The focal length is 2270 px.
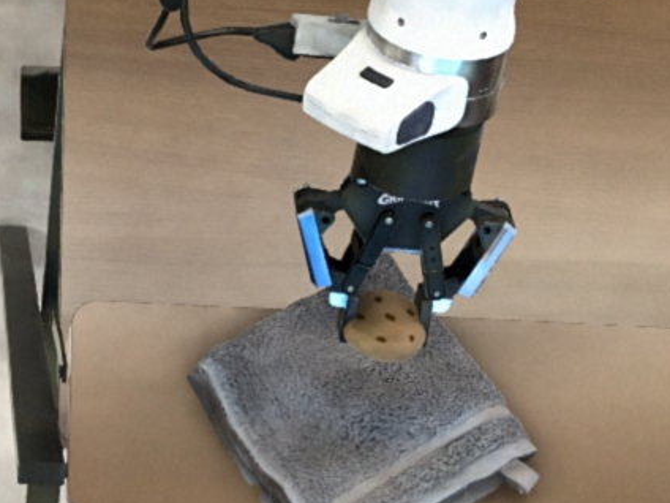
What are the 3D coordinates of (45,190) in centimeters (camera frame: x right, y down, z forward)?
(-31.6, -6.6, 248.4)

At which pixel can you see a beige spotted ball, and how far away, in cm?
(381, 310), 144.7 cm

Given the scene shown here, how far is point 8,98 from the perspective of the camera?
8.282ft

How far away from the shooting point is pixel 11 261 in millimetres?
2207

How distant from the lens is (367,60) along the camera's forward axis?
1.32 meters

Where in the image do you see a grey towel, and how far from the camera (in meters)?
(351,467), 1.486 meters

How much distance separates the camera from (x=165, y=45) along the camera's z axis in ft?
4.60

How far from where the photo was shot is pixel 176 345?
4.978ft

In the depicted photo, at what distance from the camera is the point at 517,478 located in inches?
58.91

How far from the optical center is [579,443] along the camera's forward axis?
1540mm

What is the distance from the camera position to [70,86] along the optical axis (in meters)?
1.74

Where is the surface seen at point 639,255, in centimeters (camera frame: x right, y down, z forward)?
(23.6, 0.3, 175.9)
